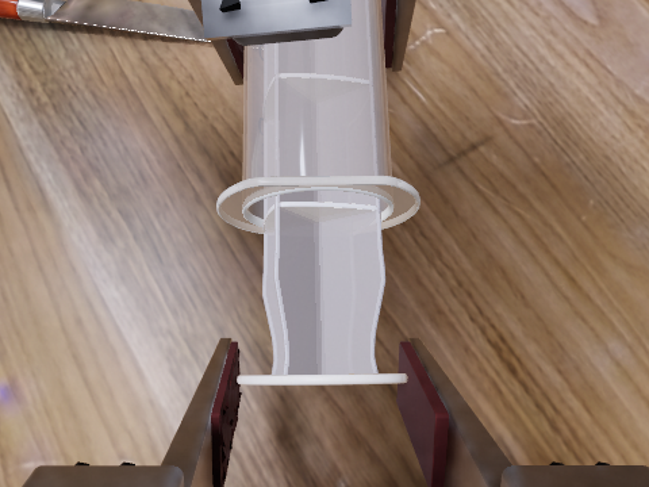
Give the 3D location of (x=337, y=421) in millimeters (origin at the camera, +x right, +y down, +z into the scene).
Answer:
(5, 70, 208)

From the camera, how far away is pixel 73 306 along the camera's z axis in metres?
0.213

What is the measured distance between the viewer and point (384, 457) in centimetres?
20.6

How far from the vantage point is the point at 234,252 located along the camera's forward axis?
0.223 meters

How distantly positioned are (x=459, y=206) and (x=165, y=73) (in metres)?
0.147

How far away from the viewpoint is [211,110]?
0.239 meters

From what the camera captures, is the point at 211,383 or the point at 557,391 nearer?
the point at 211,383

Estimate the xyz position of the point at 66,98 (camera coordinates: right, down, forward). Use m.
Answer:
(-0.119, -0.067, 0.236)

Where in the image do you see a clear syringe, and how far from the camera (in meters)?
[325, 244], 0.163 meters

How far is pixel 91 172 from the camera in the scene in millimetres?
228

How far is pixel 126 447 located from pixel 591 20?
283 mm

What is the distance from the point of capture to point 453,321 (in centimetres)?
22.1

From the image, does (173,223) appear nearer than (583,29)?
Yes

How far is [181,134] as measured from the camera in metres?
0.235

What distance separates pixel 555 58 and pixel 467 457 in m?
0.210

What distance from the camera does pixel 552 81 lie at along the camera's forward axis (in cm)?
25.2

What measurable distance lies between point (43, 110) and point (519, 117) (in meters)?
0.217

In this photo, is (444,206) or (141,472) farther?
(444,206)
